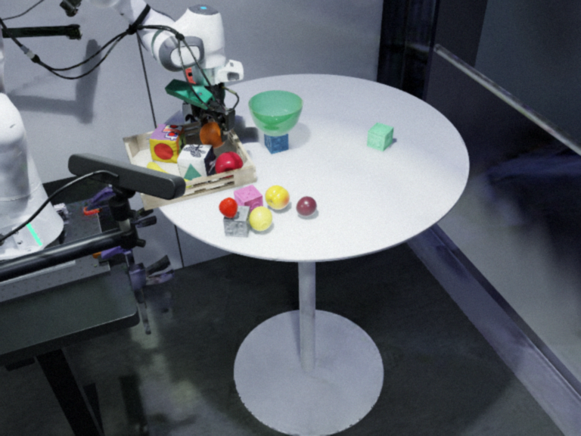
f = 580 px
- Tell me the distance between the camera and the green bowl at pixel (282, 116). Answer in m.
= 1.54
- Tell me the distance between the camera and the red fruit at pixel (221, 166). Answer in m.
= 1.50
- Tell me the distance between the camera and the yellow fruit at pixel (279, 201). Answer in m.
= 1.42
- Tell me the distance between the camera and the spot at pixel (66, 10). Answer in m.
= 1.55
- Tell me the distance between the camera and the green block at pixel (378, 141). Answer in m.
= 1.63
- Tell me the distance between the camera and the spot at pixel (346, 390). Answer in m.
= 2.25
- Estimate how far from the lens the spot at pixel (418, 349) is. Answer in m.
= 2.41
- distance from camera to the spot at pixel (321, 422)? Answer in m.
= 2.15
